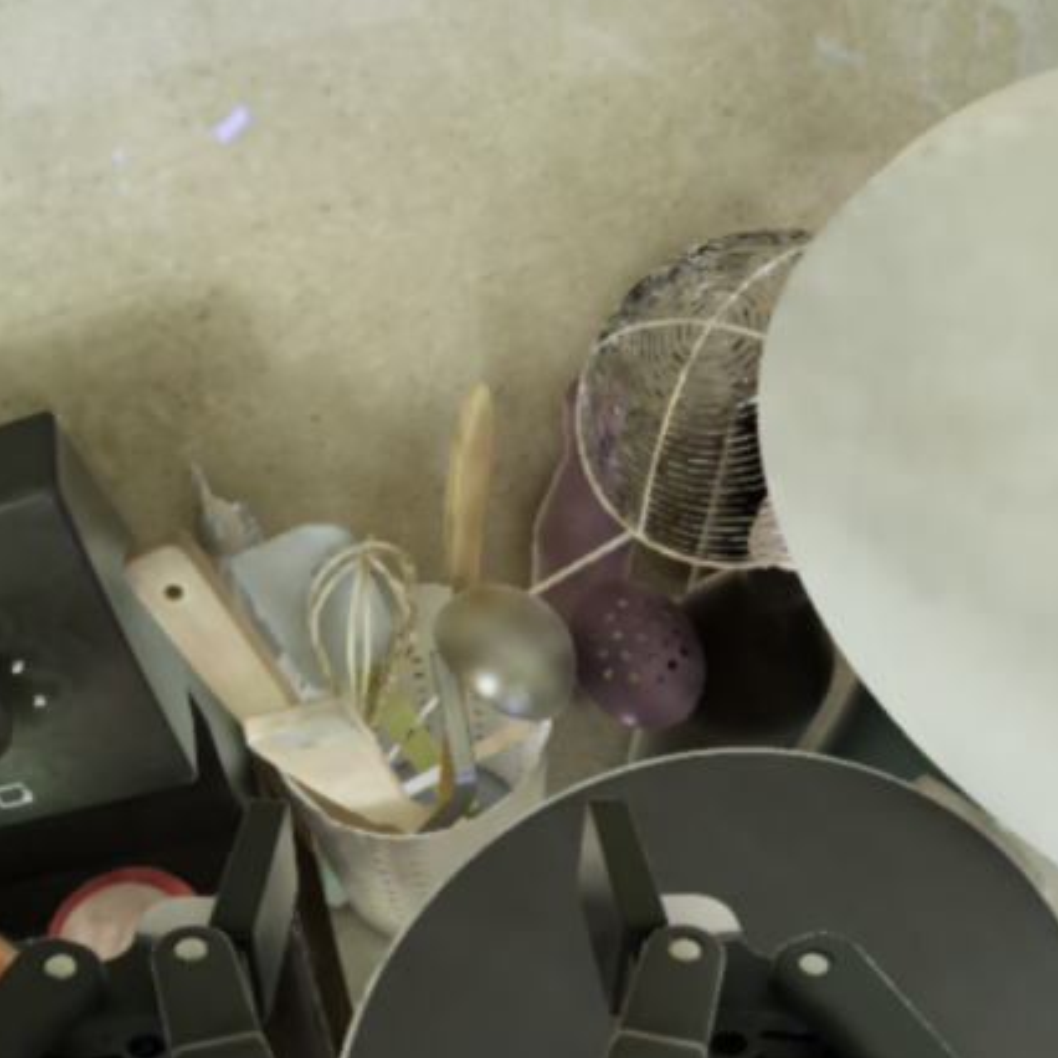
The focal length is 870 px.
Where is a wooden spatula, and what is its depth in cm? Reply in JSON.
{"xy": [346, 761], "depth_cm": 25.0}
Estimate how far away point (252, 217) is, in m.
0.299
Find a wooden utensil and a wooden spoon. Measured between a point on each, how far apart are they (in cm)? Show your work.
Wooden utensil: at (165, 592), depth ≈ 27.9 cm
Wooden spoon: at (470, 445), depth ≈ 32.0 cm
Offset across the image ≈ 11.5 cm
Depth offset = 32.0 - 27.9 = 4.1 cm
Total distance = √(offset across the image² + depth offset²) = √(11.5² + 4.1²) = 12.2 cm
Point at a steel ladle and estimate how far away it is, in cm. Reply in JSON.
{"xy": [470, 651], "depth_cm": 29.4}
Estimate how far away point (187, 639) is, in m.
0.292
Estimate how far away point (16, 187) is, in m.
0.260
